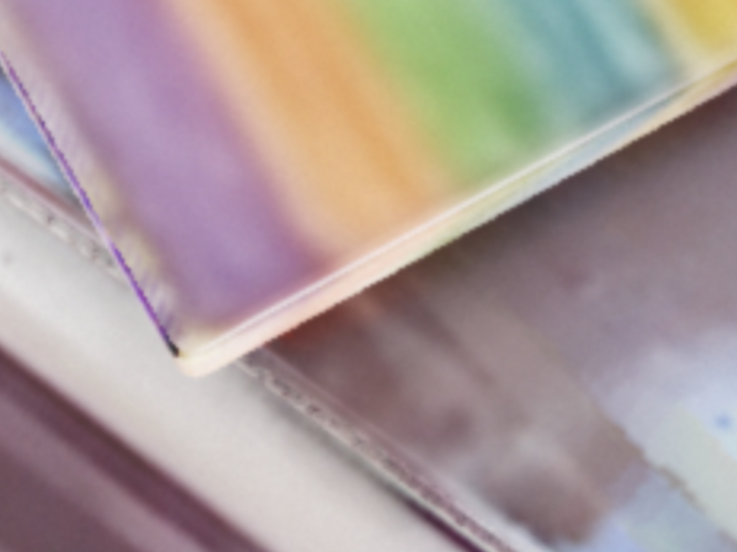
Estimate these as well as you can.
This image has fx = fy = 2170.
Q: Compute the depth of the surface at (639, 11) in camera coordinates.
A: ~10.1 inches
Q: In this picture, how far from the camera is the surface at (387, 378)?
A: ~10.6 inches
Q: What is the Euclidean distance between the surface at (515, 113) and the surface at (639, 11)?
A: ~0.8 inches
Q: The surface at (515, 113) — depth?
A: ~10.0 inches
Q: Looking at this photo, what's the depth of the surface at (553, 339)?
A: ~10.6 inches
Q: The surface at (17, 119) is how far from the camera?
A: ~10.7 inches
Q: From this vantage point, how far off is the surface at (145, 381)?
A: ~11.4 inches
Q: What is the depth value of the surface at (572, 339)?
A: ~10.6 inches
